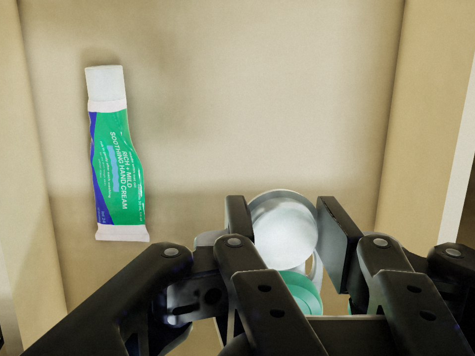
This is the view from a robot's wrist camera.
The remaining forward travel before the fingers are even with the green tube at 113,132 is 94mm.
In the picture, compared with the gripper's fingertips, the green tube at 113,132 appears higher.
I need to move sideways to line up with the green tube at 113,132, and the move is 84mm to the left.
